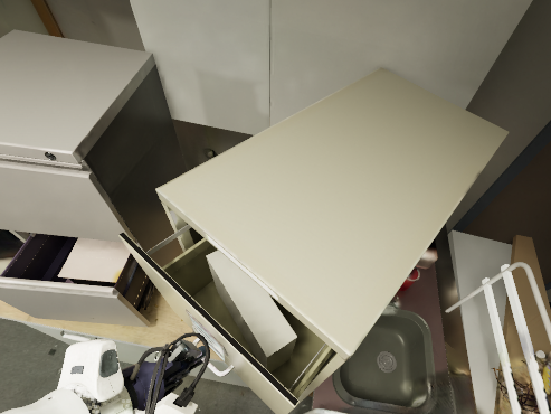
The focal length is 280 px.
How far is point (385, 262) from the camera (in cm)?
42.2
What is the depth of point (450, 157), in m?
0.595
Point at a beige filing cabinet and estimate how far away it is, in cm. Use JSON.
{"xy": [382, 162], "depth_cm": 55.2}
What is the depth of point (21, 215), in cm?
75.5
